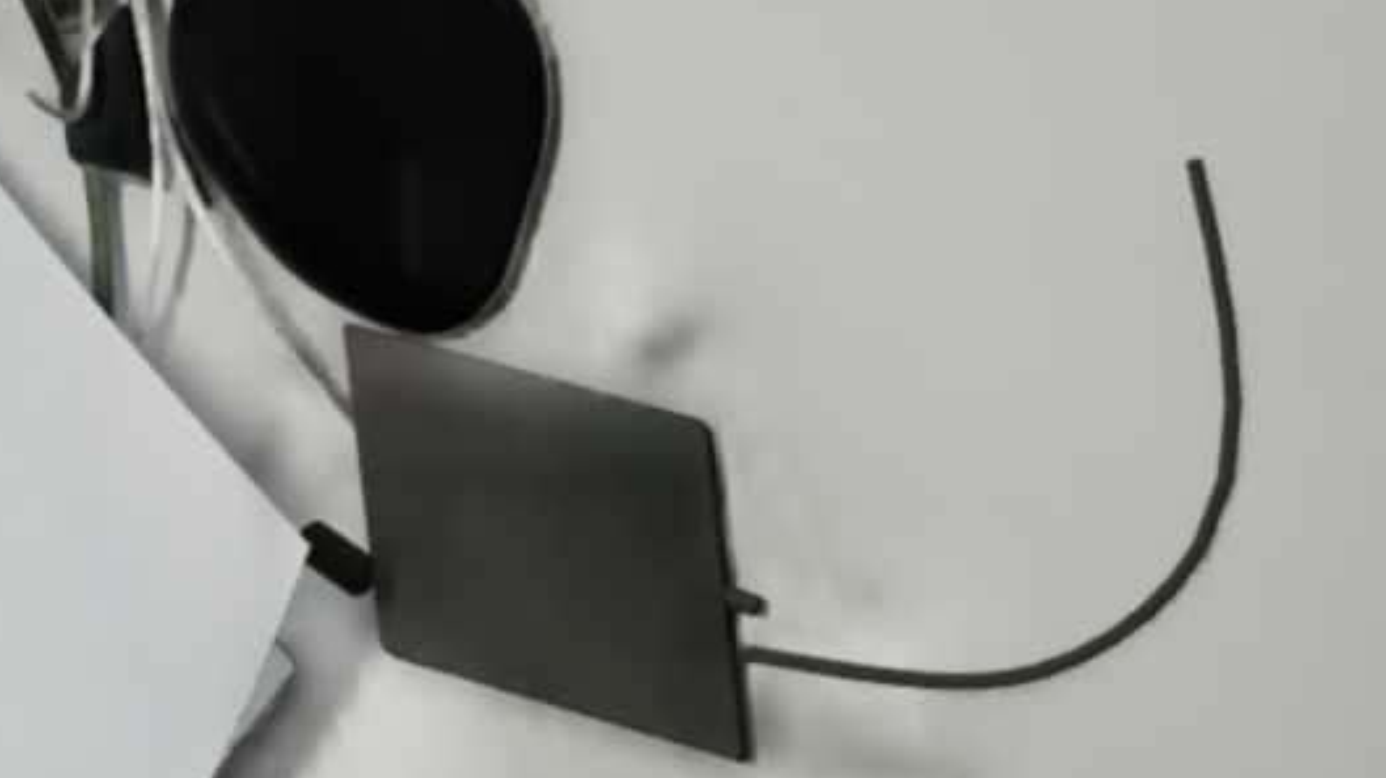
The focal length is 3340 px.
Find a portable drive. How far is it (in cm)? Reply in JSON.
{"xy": [504, 496], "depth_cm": 95.2}
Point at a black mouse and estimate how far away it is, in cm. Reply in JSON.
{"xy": [323, 116], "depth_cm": 99.0}
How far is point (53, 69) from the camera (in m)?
1.05
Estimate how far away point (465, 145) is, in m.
0.97
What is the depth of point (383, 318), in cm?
98.0
